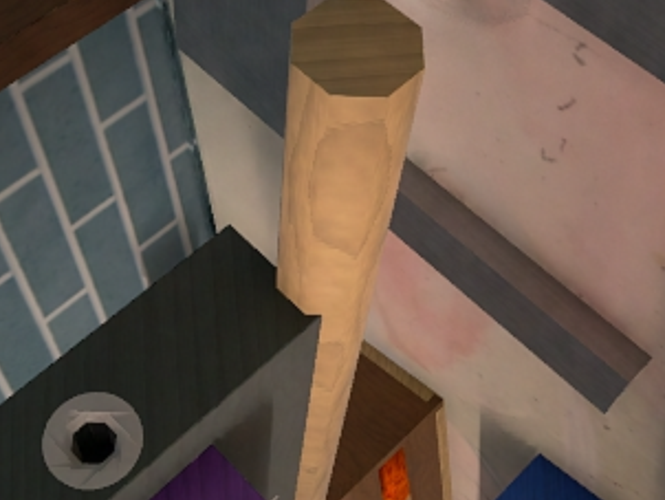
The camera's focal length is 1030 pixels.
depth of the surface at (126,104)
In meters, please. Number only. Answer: 0.617
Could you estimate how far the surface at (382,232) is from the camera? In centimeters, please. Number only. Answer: 17.3
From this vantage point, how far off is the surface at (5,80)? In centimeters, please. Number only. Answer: 39.0
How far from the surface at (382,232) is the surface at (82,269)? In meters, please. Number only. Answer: 0.535
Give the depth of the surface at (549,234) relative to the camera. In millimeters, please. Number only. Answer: 425
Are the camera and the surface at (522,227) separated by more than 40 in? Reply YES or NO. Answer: NO
